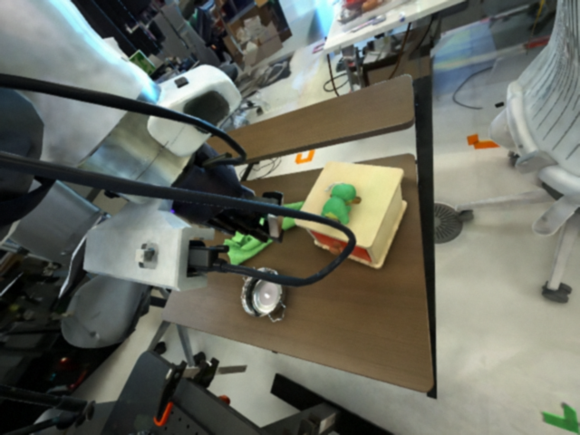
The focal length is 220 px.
**is the silver pot seen at [256, 303] further away than 200 mm from cam
Return a boolean.**
true

**is the light grey chair seen at [538, 129] further away than 1200 mm from cam
Return a boolean.**
false

**is the spot at [325, 299] further away than 770 mm from cam
Return a boolean.**
false

**is the spot at [366, 101] further away than 350 mm from cam
Return a boolean.**
true

**is the green doll seen at [332, 209] further away than 200 mm from cam
Return a boolean.**
true

**is the spot at [555, 288] further away than 1500 mm from cam
Return a boolean.**
false

**Compare the spot at [120, 172] with the spot at [304, 222]: which one is closer to the camera?**
spot at [120, 172]

**Work out how far the spot at [140, 134] is from the camera's viewpoint. (in mm)**
141

